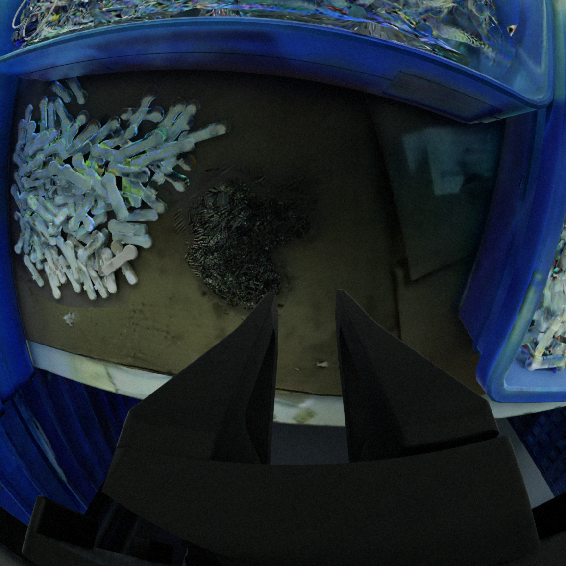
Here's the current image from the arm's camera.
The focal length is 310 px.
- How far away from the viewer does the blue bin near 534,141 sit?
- 12.8 cm
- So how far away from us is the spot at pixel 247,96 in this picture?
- 18.6 cm
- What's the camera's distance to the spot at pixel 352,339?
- 8.2 cm
